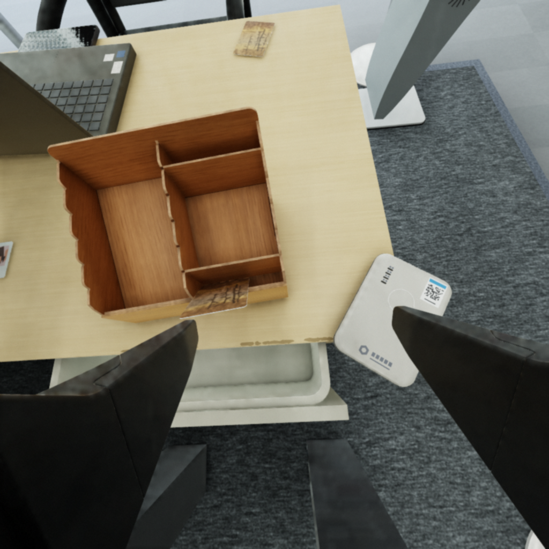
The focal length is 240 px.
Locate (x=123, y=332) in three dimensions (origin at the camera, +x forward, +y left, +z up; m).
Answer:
(0.297, 0.184, -0.071)

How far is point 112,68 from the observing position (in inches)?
16.22

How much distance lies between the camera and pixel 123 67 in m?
0.411

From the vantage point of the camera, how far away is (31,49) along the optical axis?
45.9 cm

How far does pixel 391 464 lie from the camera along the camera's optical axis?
32.52 inches

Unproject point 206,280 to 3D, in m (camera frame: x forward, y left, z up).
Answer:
(0.260, 0.073, -0.006)

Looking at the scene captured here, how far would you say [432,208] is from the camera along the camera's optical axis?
108.0 centimetres

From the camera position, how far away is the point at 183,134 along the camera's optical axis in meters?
0.218

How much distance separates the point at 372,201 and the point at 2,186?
55.6 centimetres

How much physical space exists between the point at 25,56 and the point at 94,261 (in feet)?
1.660

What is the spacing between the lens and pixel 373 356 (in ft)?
0.813

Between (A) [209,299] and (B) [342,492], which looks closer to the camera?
(A) [209,299]

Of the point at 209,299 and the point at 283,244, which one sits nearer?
the point at 209,299

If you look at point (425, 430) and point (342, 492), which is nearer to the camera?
point (342, 492)

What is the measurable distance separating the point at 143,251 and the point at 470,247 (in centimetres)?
122.2

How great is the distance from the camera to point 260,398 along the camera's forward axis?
0.286 metres

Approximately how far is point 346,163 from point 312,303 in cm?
20.4
